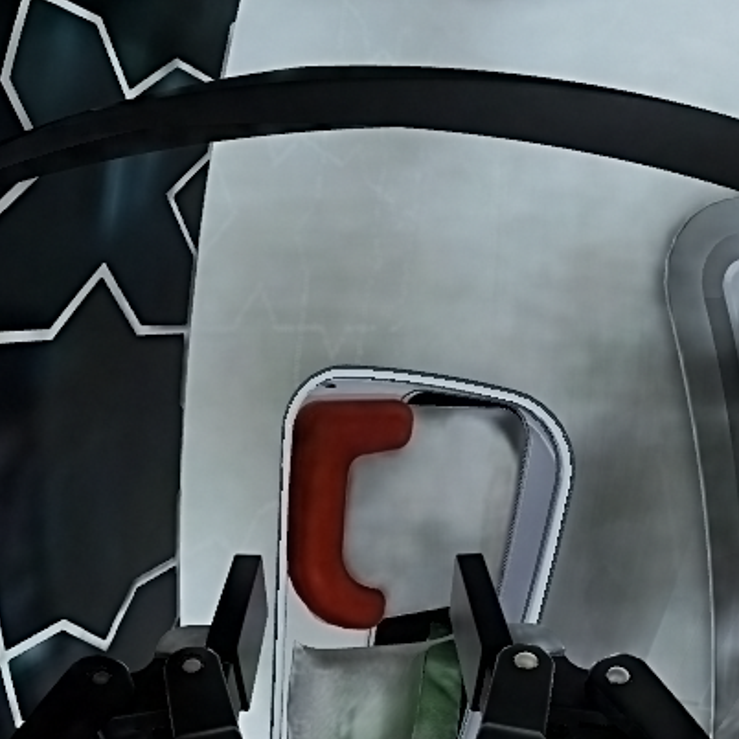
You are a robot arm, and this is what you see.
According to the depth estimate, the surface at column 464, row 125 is 2.7cm from the camera.
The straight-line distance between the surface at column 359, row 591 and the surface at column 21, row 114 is 17.6cm.
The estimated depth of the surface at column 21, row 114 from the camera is 13.2cm.
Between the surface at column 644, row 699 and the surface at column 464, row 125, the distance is 10.3cm.
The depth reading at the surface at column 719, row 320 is 15.9cm.
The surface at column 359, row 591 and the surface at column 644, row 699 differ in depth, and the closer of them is the surface at column 644, row 699.
